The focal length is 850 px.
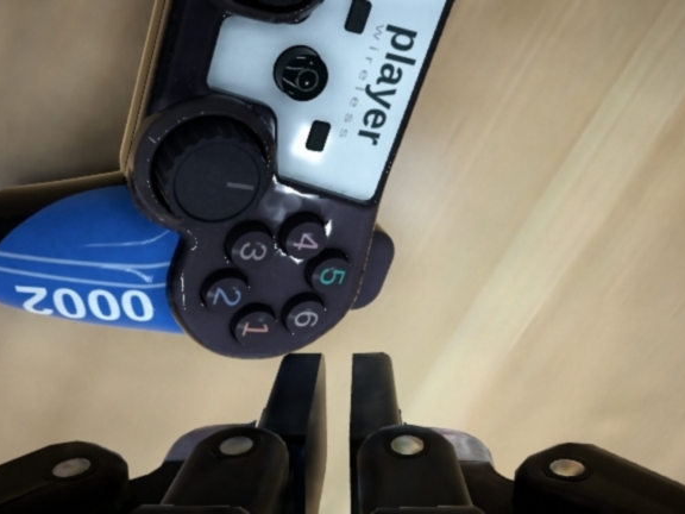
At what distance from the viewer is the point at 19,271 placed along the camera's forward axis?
18.5 cm

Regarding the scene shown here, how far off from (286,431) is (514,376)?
0.20 meters

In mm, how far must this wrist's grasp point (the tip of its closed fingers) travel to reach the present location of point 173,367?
112

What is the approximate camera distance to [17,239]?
184mm

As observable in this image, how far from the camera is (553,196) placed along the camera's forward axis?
0.26 m

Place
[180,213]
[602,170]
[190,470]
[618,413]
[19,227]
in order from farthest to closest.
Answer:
[618,413], [602,170], [19,227], [180,213], [190,470]

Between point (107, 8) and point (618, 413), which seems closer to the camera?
point (107, 8)

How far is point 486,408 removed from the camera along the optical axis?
303mm

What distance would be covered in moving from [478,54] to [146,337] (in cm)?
12.1

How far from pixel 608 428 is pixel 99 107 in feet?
0.76

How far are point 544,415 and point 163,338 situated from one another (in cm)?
14.9

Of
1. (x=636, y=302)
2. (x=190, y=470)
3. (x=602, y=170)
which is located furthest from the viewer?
(x=636, y=302)

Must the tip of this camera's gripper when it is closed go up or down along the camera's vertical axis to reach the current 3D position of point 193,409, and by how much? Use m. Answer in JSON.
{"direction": "down", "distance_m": 0.021}

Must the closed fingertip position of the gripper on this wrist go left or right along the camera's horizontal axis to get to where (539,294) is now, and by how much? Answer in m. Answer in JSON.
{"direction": "right", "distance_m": 0.067}

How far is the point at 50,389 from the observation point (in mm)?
241

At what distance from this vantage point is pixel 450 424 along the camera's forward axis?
30.1 cm

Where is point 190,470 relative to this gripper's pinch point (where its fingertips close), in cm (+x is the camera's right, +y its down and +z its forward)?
(-1.7, -0.1, -5.2)

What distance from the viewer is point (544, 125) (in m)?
0.25

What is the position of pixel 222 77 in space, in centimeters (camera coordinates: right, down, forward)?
(-2.3, -3.4, 16.4)

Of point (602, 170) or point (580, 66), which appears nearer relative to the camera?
point (580, 66)

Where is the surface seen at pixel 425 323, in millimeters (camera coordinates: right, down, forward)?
(27, 21, 272)

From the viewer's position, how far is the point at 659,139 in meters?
0.26

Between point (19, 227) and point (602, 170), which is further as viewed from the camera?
point (602, 170)

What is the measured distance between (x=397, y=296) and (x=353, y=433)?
5.96 inches

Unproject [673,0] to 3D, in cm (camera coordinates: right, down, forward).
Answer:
(9.5, -7.3, 24.0)

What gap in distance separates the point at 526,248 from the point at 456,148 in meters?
0.05

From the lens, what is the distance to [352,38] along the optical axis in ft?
0.56
